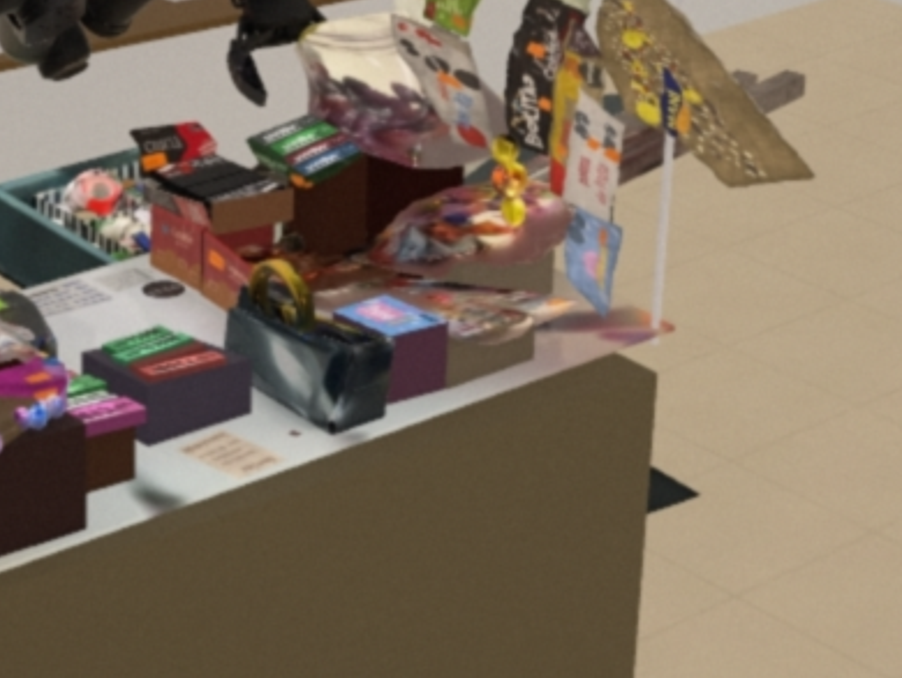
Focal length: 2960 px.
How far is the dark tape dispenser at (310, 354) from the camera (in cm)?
323.2
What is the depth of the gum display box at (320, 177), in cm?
342.2
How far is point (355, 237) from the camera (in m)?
3.417
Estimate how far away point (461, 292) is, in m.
3.333
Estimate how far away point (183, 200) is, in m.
3.382
